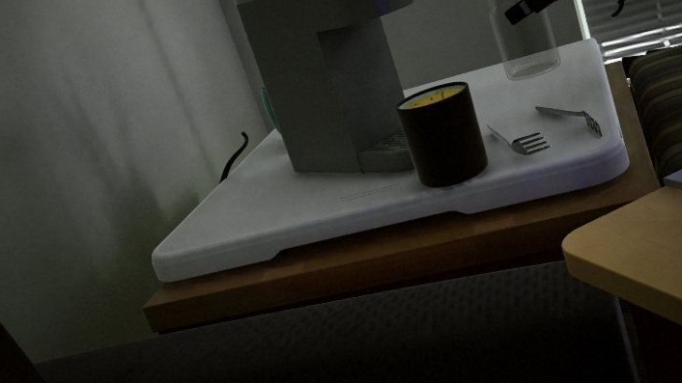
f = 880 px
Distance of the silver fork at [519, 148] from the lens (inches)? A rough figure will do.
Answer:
40 in
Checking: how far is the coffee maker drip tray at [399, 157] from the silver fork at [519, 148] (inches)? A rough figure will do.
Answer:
6 in
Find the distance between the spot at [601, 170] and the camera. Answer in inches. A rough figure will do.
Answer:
37 in
